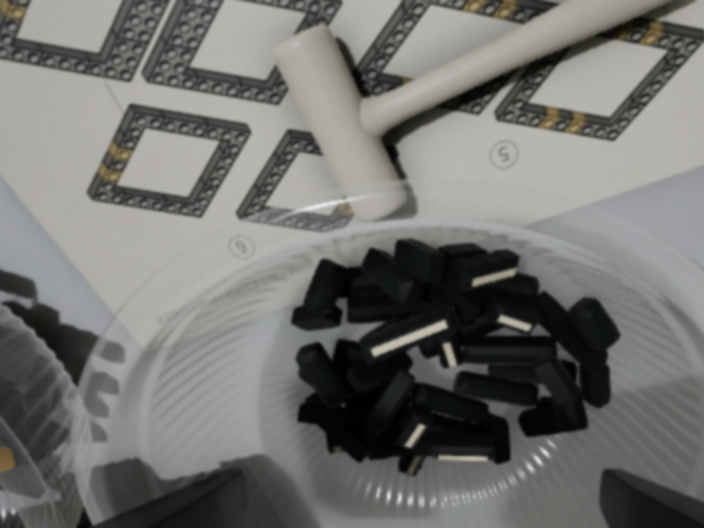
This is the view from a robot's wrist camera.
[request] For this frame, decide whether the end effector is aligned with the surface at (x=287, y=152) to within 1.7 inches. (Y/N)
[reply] N.
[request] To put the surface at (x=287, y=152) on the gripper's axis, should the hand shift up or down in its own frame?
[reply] Up.
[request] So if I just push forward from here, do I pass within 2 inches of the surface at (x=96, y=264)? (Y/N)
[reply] N.
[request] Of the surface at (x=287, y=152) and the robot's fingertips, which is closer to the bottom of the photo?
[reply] The robot's fingertips.
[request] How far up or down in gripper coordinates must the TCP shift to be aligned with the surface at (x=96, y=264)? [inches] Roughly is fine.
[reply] Up 2 inches.
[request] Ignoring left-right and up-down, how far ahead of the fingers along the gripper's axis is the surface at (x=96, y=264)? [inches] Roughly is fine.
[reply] 2 inches.
